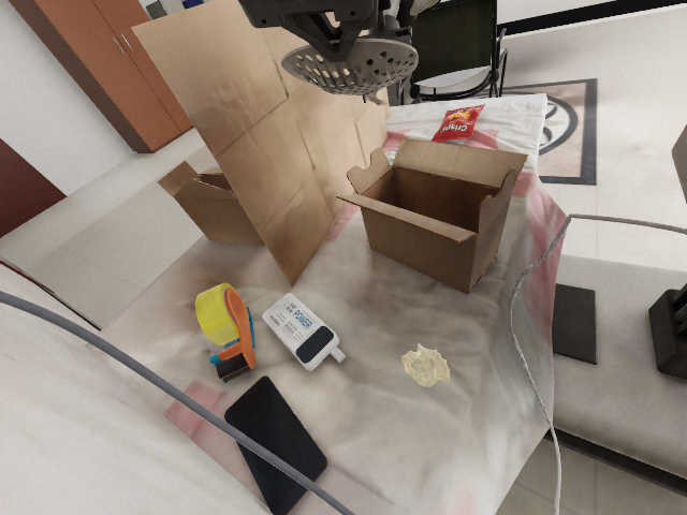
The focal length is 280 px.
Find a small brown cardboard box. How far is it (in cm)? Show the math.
Location: (446, 241)
Edges: (349, 180), (504, 226)
Size in the image = sqrt((504 - 349)^2 + (226 - 180)^2) = 162 px
Real size: about 25.6 cm
Depth = focal length * real size / size in the image = 280 * 25.6 / 162 = 44.2 cm
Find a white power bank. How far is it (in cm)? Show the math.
Location: (315, 338)
Edges: (288, 348), (321, 320)
Size in the image = sqrt((321 - 288)^2 + (348 - 320)^2) = 43 px
Real size: about 6.8 cm
Depth = focal length * real size / size in the image = 280 * 6.8 / 43 = 44.3 cm
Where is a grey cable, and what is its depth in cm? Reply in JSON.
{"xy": [338, 506], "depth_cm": 25.1}
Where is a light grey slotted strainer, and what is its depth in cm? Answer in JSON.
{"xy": [321, 81], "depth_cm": 26.1}
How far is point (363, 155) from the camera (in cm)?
76.6
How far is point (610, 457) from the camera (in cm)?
56.0
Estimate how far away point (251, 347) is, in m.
0.477
